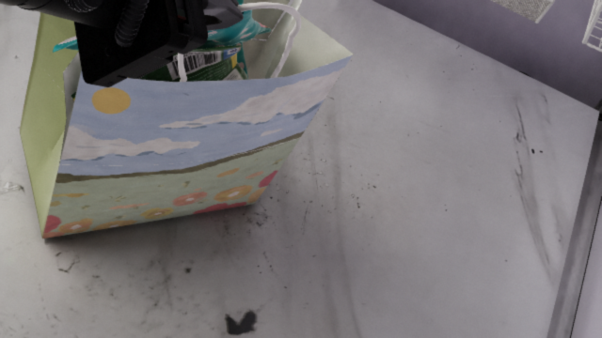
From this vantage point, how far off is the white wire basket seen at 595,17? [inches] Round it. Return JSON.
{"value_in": 25}
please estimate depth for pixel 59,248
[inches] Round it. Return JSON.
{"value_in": 31}
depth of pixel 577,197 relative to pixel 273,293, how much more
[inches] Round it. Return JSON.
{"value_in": 7}
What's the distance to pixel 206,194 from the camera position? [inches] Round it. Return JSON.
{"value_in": 32}
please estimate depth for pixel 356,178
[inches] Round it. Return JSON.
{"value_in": 37}
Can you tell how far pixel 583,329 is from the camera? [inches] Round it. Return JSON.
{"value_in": 34}
